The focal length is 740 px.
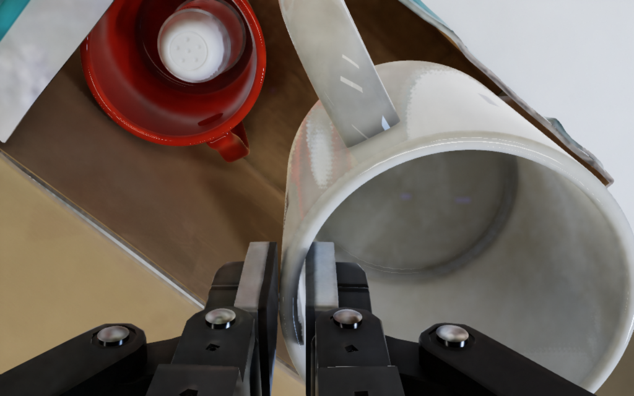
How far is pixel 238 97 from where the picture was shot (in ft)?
1.258

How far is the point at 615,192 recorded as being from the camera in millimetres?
475

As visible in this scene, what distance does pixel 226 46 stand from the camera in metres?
0.378

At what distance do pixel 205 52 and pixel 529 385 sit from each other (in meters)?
0.282

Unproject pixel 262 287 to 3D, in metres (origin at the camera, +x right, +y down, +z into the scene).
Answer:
(-0.011, 0.018, 0.150)

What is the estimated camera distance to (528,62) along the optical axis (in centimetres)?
44.4

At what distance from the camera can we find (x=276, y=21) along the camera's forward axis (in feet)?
1.410

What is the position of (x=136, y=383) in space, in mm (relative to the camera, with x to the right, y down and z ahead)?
(-30, 31, 124)

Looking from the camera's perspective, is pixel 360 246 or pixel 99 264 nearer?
pixel 360 246

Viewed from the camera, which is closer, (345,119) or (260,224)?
(345,119)

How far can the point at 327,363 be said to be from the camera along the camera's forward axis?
12.0cm

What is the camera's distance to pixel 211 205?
0.384 meters

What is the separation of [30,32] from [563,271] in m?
0.204

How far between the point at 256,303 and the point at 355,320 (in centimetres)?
2.2

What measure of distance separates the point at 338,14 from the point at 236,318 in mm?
72

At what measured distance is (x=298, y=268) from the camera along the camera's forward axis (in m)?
0.161

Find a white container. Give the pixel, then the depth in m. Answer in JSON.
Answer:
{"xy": [184, 38], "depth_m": 0.360}
